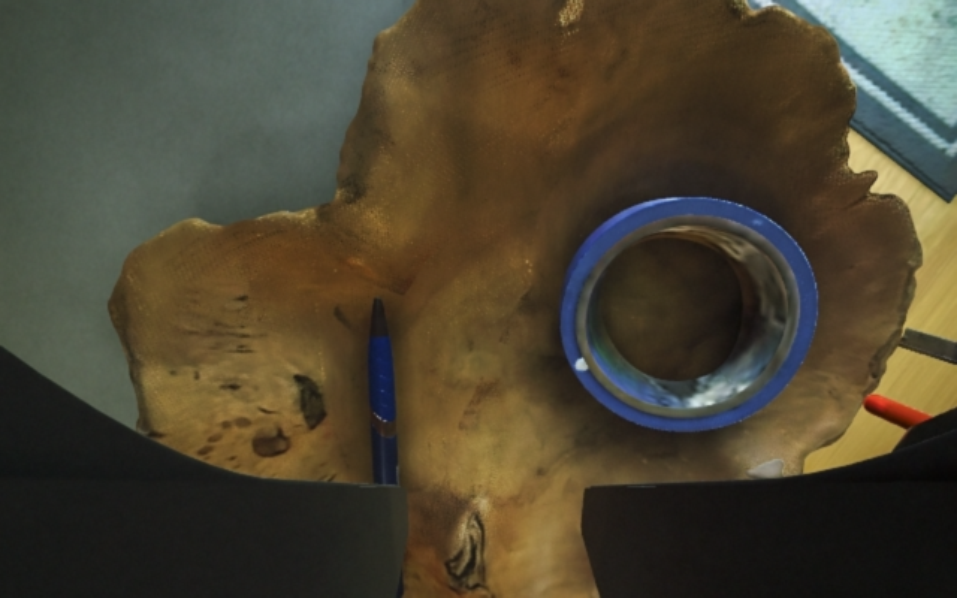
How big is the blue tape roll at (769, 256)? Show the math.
Real size ~ 9.5 cm
Opposite edges: (559, 314), (817, 314)
Size in the image = 817 - 559 = 258 px
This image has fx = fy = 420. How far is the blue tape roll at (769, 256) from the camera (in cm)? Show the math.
Depth = focal length * real size / size in the image = 420 * 9.5 / 258 = 15.5 cm
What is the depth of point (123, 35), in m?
0.168
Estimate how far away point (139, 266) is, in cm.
13.9
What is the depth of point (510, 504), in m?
0.193
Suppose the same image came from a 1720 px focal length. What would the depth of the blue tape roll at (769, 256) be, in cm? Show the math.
Depth = focal length * real size / size in the image = 1720 * 9.5 / 258 = 63.3 cm
